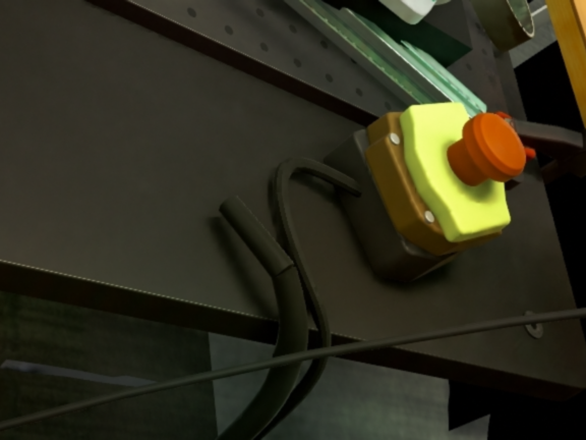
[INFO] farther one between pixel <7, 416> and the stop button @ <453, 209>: pixel <7, 416>
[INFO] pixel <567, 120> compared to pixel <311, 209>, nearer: pixel <311, 209>
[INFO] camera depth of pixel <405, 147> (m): 0.572
